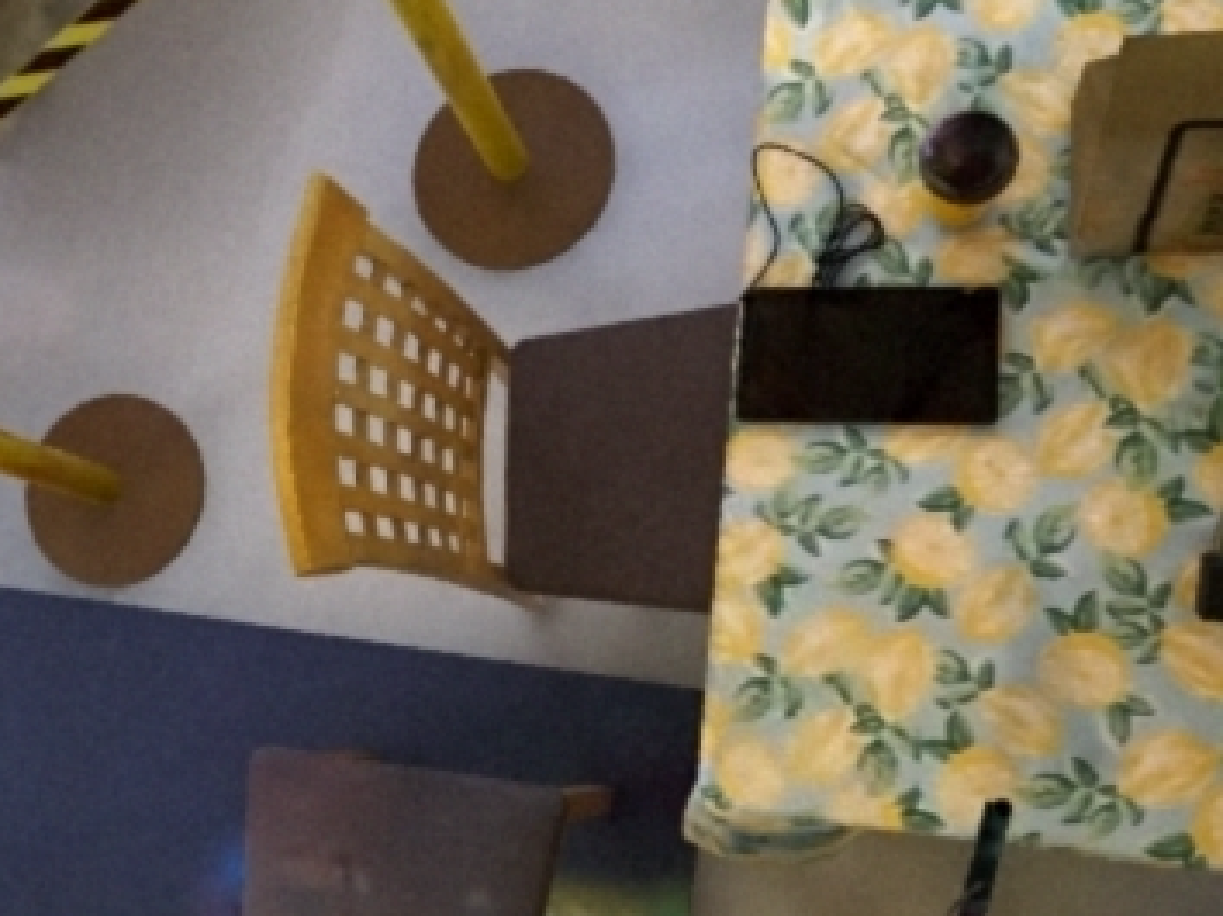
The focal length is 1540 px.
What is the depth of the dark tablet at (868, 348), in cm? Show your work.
Real span ≈ 14.6 cm
Opposite edges: (868, 286), (868, 424)
Span in pixels = 424 − 286 = 138 px
Depth = focal length × real span / span in pixels = 1540 × 14.6 / 138 = 162.9 cm
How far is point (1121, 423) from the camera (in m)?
1.53
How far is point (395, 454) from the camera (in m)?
1.77
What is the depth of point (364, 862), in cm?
198.6
